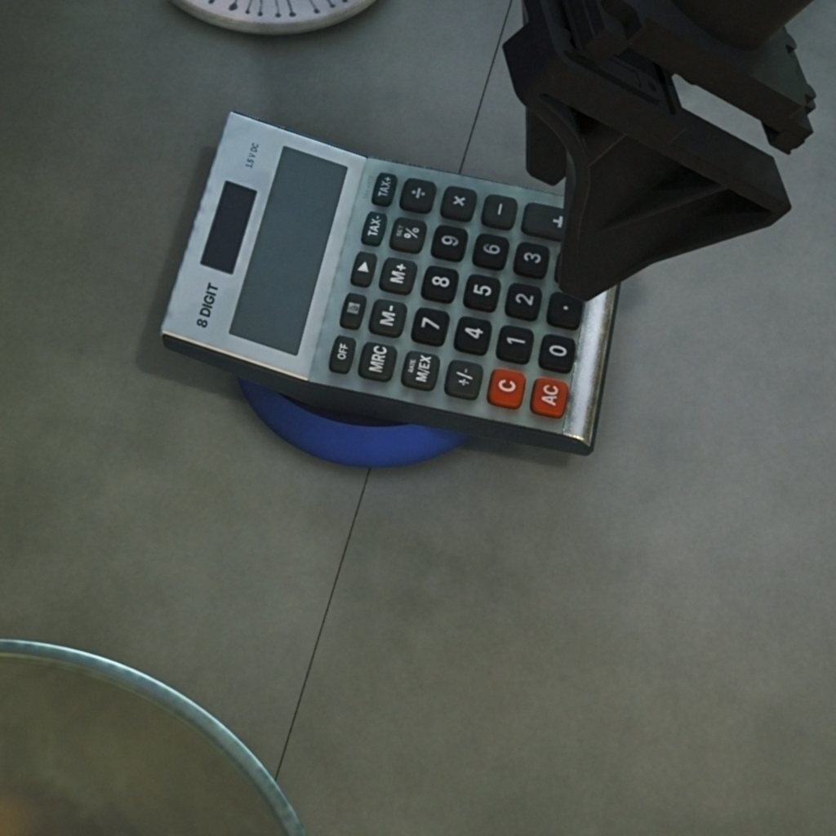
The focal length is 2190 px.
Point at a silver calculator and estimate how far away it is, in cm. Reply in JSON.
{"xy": [490, 317], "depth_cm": 71.9}
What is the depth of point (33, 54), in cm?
83.0
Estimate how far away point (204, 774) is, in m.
0.594
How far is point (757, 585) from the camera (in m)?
0.711
